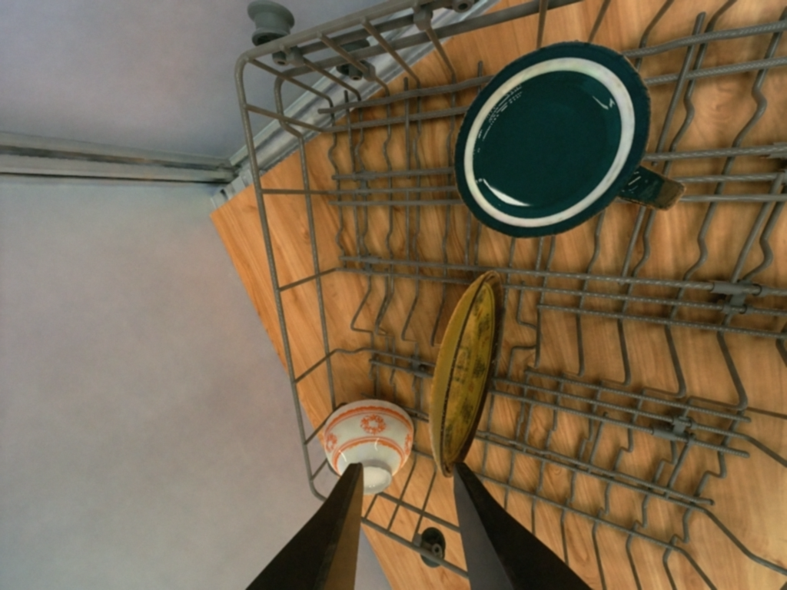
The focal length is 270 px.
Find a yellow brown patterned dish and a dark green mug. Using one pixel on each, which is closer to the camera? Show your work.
Yellow brown patterned dish: pixel (455, 419), depth ≈ 22.0 cm
Dark green mug: pixel (518, 171), depth ≈ 13.6 cm
Comparison: 13.6 < 22.0
Closer: dark green mug
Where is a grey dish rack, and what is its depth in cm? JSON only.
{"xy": [273, 42], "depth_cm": 16.7}
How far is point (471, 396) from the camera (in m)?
0.25
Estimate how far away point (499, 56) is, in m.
0.20
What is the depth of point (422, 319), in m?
0.30
